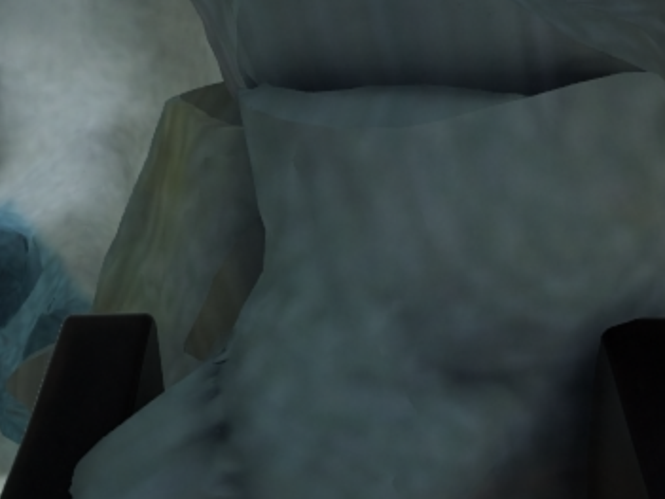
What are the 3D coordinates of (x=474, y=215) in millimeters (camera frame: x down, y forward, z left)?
(-2, 79, -10)

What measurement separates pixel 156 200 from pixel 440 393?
59 millimetres

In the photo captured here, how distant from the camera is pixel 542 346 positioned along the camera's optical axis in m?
0.082

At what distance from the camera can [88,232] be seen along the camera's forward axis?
0.204 metres

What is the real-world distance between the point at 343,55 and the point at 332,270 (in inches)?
0.79

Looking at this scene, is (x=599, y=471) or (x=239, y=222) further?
(x=239, y=222)

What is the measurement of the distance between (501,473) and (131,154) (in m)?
0.120

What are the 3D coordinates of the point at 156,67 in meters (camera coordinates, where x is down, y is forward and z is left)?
(-0.029, 0.177, 0.028)

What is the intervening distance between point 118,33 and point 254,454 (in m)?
0.114

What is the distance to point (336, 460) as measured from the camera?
0.244 feet

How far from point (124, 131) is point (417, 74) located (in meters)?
0.105

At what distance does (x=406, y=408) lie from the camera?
7.6cm

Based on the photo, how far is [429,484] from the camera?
0.239 feet

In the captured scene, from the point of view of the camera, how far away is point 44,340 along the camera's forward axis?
21.8cm

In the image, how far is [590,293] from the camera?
81 mm

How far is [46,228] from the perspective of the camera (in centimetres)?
19.8

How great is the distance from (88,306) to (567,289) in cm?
15.3

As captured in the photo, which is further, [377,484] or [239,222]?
[239,222]

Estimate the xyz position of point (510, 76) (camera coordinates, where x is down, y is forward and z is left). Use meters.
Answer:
(-0.014, 0.090, -0.015)

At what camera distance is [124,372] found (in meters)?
0.081
